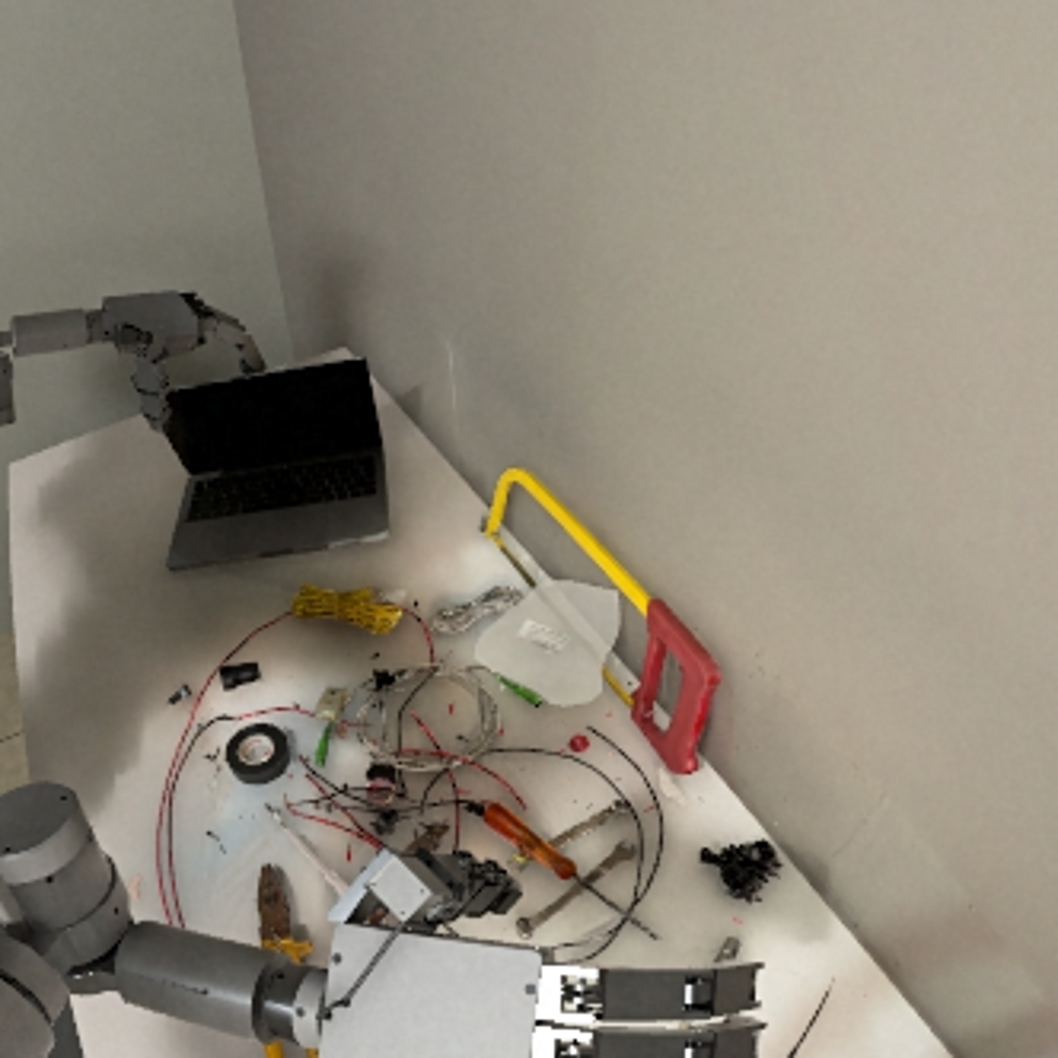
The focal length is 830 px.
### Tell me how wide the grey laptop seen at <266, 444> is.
Something like 0.300 m.

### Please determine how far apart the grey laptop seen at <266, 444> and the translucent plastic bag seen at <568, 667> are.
Somewhere around 0.575 m.

